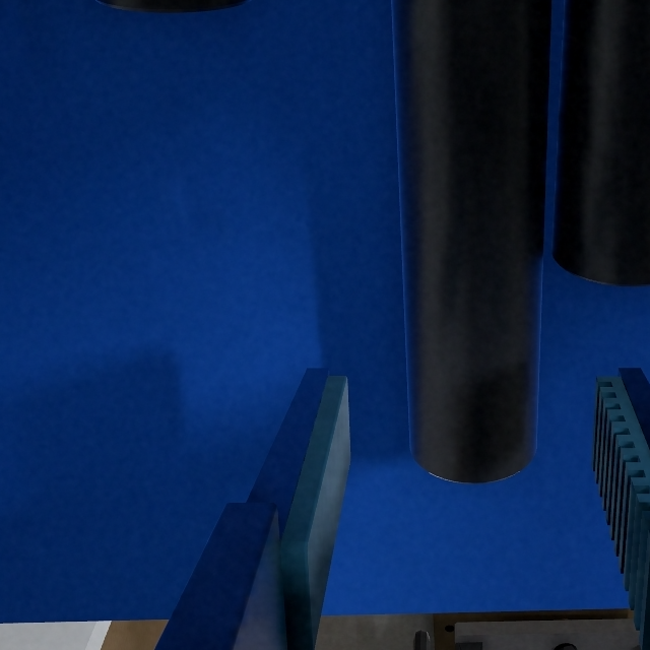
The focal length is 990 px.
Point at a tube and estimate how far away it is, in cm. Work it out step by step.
Pixel: (461, 349)
Opposite edges: (401, 242), (543, 242)
Apparent size = 543 - 401 = 142 px
Physical size ≈ 2.4 cm
Depth = focal length × physical size / apparent size = 990 × 2.4 / 142 = 16.7 cm
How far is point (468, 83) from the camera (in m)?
0.149
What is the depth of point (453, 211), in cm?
15.9
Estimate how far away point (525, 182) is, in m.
0.160
